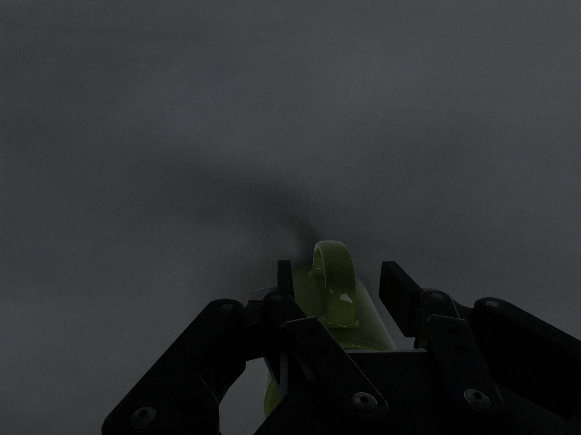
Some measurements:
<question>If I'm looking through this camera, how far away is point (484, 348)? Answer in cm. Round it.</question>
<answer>About 12cm from the camera.</answer>
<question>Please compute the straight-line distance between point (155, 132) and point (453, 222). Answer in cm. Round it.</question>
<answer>It comes to 23cm.</answer>
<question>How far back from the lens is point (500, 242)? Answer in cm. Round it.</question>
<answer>Depth: 26cm.</answer>
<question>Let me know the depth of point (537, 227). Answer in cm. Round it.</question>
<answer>I'd say 25cm.</answer>
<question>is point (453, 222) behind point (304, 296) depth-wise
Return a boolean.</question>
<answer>True</answer>
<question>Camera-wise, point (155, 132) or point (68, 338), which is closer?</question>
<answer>I'd say point (155, 132).</answer>
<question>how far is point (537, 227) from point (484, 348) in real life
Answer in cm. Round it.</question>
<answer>Just about 19cm.</answer>
